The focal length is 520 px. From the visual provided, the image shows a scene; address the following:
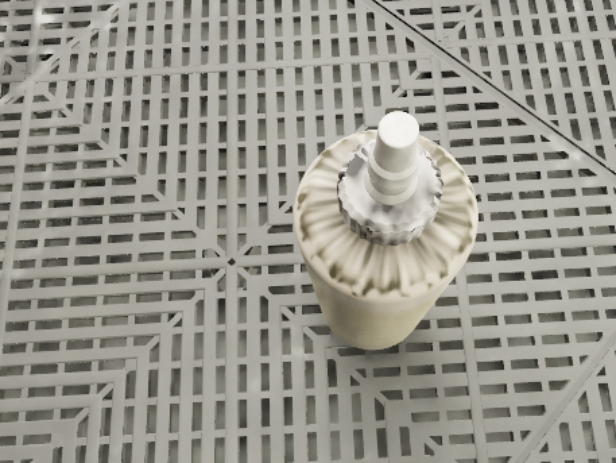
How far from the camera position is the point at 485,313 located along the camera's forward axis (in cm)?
30.0

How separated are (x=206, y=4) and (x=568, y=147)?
27.5 centimetres

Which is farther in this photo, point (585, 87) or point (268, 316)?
point (585, 87)

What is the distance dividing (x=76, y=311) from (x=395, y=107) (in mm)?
240

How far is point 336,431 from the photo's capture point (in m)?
0.293

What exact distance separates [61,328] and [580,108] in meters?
0.358

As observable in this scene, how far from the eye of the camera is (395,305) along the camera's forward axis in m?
0.165

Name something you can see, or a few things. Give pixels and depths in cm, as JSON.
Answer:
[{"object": "cream cylindrical bottle", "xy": [361, 297], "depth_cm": 16.2}]

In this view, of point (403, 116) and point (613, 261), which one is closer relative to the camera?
point (403, 116)

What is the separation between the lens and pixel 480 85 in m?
0.352

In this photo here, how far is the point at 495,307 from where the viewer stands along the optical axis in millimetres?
301

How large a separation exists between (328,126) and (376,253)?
0.206 meters

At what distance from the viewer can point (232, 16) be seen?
0.383 m

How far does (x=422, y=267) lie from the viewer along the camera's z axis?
15.7 cm

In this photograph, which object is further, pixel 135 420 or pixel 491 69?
pixel 491 69

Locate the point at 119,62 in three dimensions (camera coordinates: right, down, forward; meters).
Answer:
(-0.130, -0.116, 0.379)

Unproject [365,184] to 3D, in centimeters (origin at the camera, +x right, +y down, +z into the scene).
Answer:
(1.7, -1.3, 14.6)

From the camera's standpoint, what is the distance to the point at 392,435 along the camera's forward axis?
0.927ft
